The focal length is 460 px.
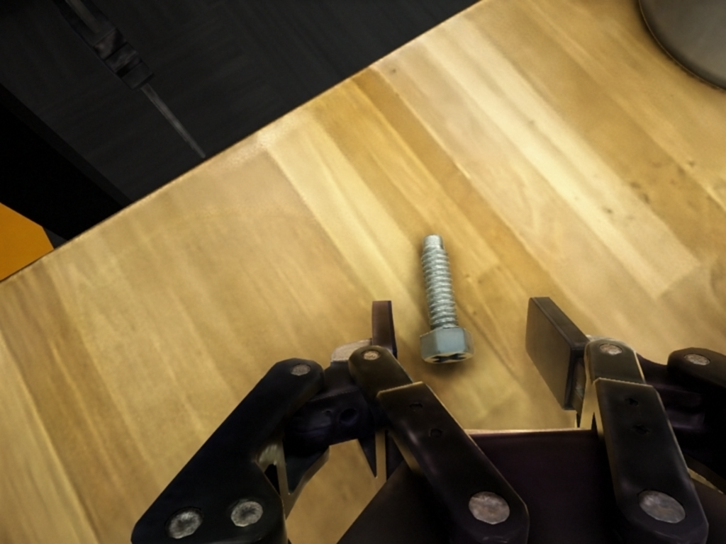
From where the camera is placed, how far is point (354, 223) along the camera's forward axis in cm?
20.2

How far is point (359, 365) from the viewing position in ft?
0.387

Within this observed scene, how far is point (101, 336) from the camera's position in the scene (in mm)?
190

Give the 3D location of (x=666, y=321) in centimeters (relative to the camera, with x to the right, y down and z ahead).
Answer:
(12.3, 2.0, 18.8)

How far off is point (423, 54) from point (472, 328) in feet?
0.445

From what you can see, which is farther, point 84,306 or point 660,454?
point 84,306

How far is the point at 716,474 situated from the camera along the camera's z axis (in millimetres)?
109

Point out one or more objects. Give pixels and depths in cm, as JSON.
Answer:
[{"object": "grey bolt", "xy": [444, 322], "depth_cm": 17.6}]

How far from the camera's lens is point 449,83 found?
0.222 metres

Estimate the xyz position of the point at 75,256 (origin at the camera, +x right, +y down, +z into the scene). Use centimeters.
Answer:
(-12.4, -0.7, 20.0)

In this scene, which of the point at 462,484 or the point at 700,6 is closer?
the point at 462,484

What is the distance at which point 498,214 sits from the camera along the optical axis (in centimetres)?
20.3

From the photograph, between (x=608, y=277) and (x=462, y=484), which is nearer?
(x=462, y=484)

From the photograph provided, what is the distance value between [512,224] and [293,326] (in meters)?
0.103

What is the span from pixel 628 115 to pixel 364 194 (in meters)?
0.129

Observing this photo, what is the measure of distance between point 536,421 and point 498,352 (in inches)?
1.14

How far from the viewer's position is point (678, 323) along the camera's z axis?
7.40 inches

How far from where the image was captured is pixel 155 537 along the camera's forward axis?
0.073m
